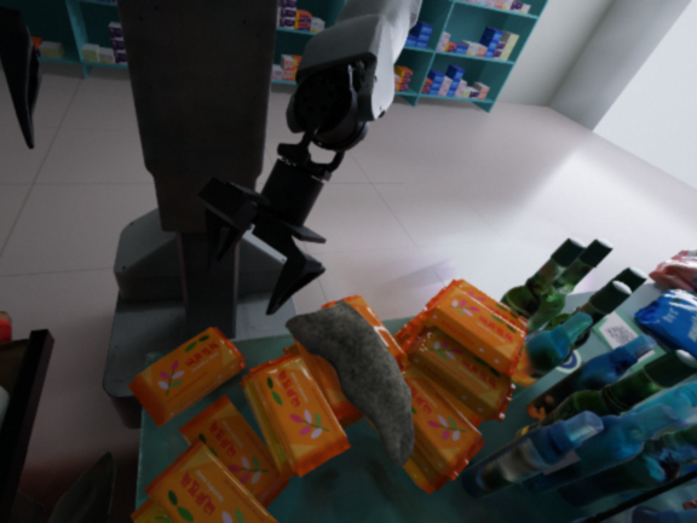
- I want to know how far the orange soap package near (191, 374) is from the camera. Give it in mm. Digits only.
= 398
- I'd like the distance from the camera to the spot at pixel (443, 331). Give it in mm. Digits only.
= 482
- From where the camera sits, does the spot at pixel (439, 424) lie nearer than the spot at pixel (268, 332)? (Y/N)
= Y
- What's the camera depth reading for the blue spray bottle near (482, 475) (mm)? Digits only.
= 423
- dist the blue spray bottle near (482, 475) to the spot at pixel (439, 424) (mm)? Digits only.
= 79
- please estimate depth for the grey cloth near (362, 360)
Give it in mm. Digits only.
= 412
